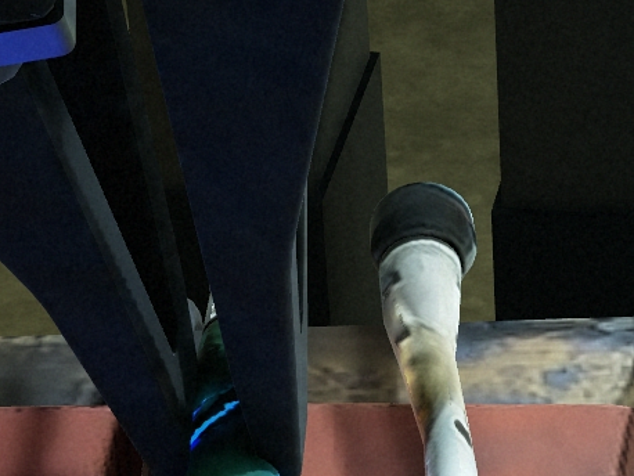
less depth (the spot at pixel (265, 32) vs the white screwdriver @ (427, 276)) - the spot at pixel (265, 32)
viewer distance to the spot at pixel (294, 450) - 0.345 m
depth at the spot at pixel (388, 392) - 0.408 m
